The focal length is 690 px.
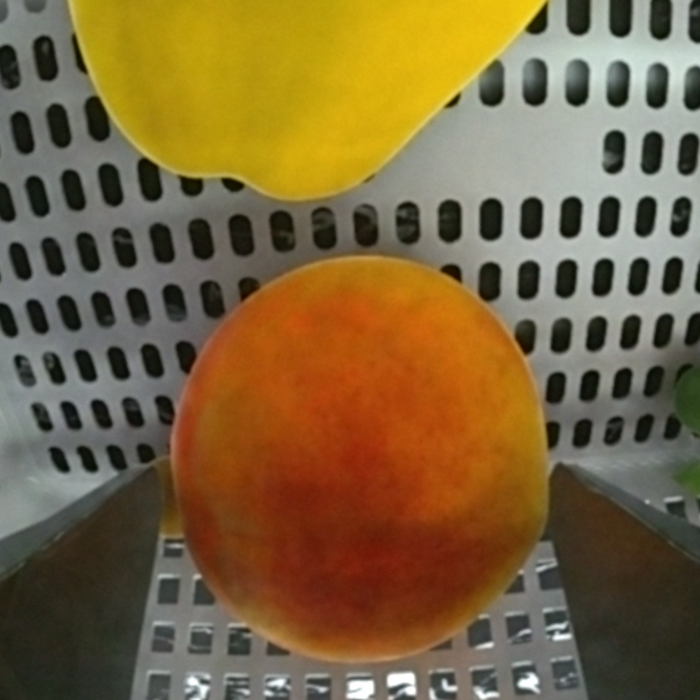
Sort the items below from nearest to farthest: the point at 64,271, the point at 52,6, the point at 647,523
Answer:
1. the point at 647,523
2. the point at 52,6
3. the point at 64,271

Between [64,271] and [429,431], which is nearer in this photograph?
[429,431]

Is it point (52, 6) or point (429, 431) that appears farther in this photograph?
point (52, 6)

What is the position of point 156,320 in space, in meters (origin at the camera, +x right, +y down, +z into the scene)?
(-0.048, -0.007, 0.165)

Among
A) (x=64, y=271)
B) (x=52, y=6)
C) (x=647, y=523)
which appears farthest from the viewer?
(x=64, y=271)

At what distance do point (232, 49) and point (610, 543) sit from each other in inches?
3.94

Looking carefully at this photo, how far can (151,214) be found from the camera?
15.0cm

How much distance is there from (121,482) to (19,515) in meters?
0.082

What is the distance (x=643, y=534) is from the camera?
100mm

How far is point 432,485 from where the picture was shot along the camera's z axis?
4.00 inches

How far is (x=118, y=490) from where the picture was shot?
123mm

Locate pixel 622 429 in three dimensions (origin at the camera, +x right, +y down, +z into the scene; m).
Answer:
(0.077, 0.022, 0.183)

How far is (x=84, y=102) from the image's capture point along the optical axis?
0.137 metres

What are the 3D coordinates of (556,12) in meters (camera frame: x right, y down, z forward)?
(0.042, -0.070, 0.126)

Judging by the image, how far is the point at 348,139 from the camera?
0.299ft

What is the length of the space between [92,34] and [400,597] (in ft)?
0.313

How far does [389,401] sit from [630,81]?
0.299 ft

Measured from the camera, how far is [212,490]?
0.371 ft

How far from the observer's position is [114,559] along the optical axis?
11.8 centimetres

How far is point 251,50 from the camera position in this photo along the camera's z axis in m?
0.080

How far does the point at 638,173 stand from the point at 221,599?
128mm

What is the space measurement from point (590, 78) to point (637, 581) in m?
0.101
